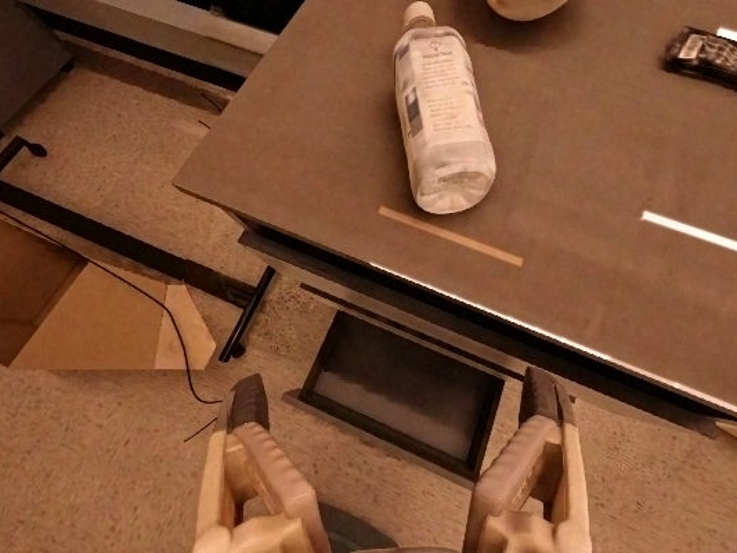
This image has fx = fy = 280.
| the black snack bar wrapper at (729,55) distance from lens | 0.246 m |
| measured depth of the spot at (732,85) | 0.247 m |
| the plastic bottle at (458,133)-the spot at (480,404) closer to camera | the plastic bottle at (458,133) |
